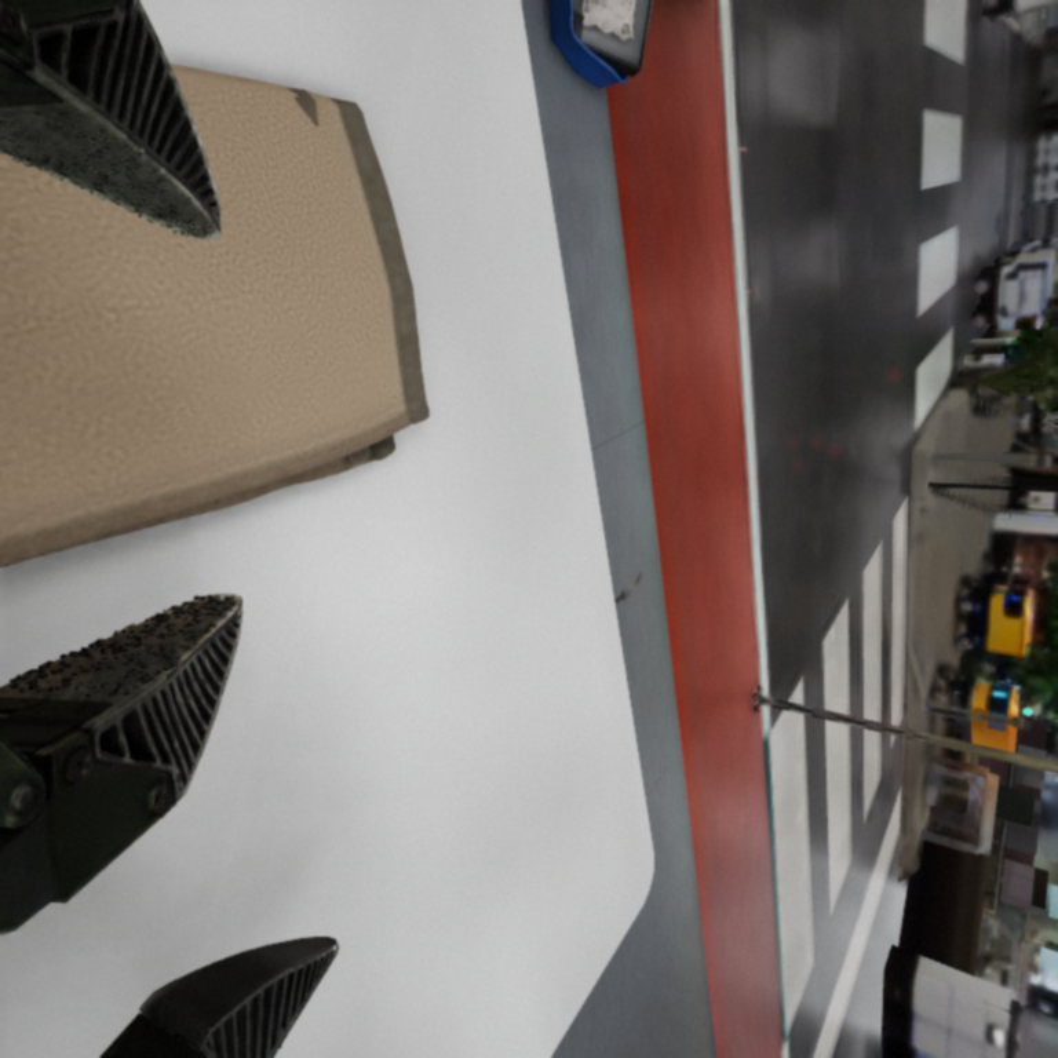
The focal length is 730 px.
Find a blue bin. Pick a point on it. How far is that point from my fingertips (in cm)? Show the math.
Where the fingertips would meet: at (248, 422), depth ≈ 19.8 cm
Blue bin: at (558, 26), depth ≈ 170.9 cm
Ahead = object depth − fingertip depth = 170.9 − 19.8 = 151.1 cm
Right of the fingertips ≈ 14.6 cm
Down from the fingertips ≈ -115.4 cm
Distance = √(ahead² + right² + down²) = √(151.1² + 14.6² + (-115.4)²) = 190.7 cm
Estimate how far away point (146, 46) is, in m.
0.13
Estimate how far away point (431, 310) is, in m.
0.41
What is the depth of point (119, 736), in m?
0.12
